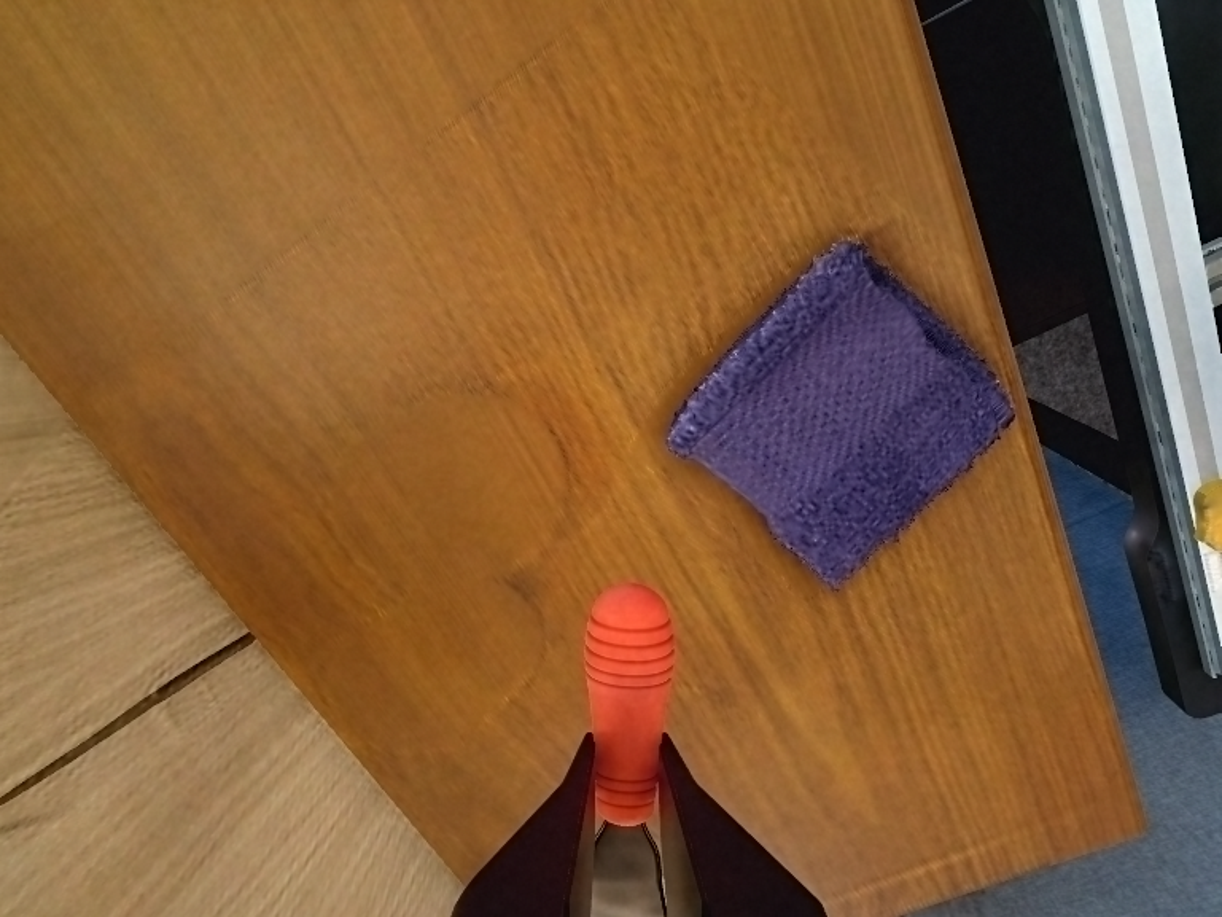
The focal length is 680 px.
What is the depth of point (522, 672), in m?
0.321
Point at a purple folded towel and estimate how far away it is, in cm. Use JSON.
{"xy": [788, 435], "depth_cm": 26.2}
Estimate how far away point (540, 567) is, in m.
0.300
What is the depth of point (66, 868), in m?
0.205
